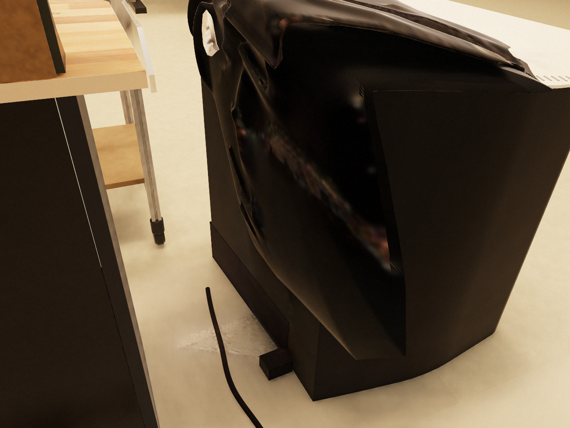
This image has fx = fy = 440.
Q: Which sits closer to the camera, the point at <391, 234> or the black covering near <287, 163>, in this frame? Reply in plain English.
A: The closer one is the point at <391, 234>.
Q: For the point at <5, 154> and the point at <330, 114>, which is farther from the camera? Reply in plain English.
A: The point at <330, 114>, by depth.
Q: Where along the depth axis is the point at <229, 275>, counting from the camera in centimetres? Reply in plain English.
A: It's roughly 90.5 cm from the lens.
